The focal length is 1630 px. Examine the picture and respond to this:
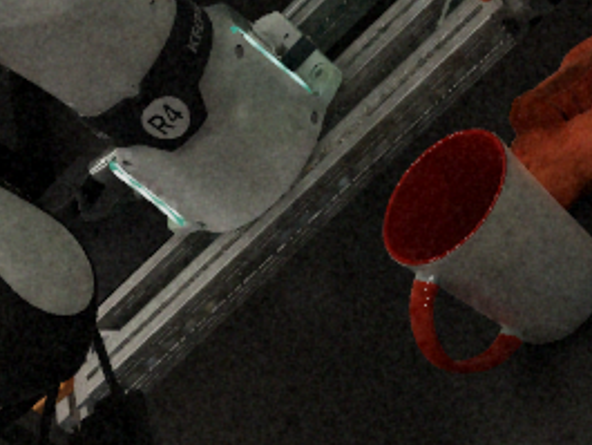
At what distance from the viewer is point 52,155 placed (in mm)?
1677

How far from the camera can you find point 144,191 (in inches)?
50.18

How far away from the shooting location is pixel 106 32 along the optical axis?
114.4cm

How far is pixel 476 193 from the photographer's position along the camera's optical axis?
0.958 metres

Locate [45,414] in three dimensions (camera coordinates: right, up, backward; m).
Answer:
(-0.126, -0.097, -0.832)

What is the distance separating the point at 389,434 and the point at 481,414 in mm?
73

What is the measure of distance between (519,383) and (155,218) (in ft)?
1.605

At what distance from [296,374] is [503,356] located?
0.711 ft

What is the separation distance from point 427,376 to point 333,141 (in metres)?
0.266

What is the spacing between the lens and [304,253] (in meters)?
1.180

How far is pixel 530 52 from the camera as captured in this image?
1.114m

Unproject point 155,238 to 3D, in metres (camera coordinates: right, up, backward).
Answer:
(-0.115, -0.013, -1.342)

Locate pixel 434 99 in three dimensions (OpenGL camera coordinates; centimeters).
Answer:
(10.2, 9.0, -119.8)

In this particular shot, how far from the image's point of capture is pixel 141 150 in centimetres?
121.3

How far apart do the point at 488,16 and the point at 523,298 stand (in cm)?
31.1

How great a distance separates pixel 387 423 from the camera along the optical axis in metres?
1.015

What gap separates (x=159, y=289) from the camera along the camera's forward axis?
4.415ft
